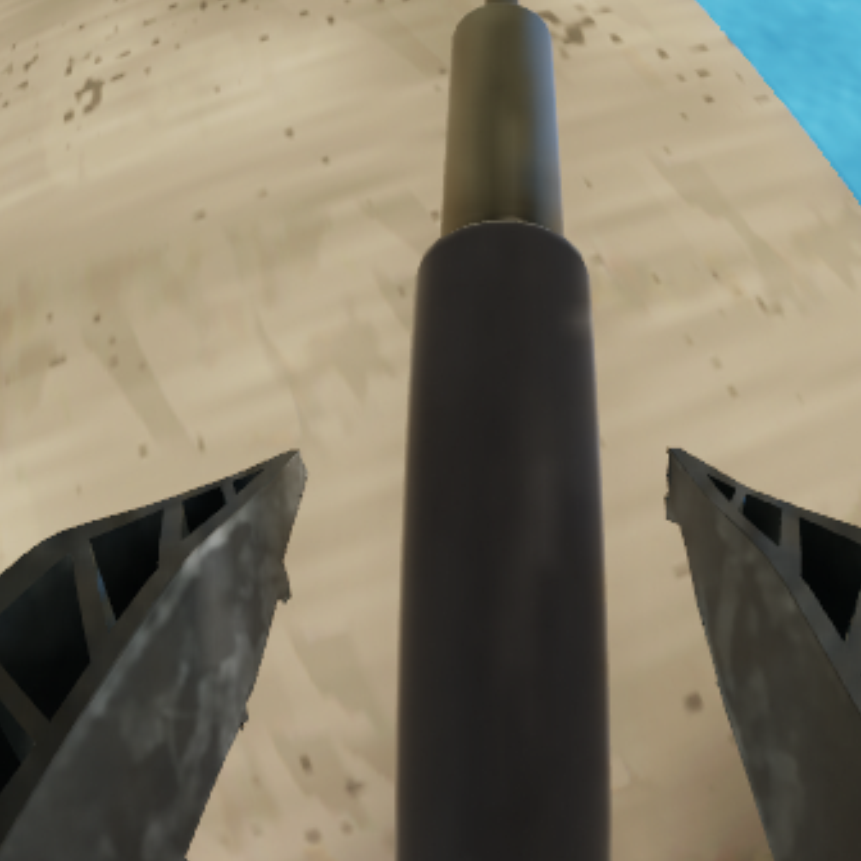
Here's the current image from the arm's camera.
offset to the surface at x=800, y=98, gripper frame: 0.075 m right, 0.056 m up, 0.088 m forward
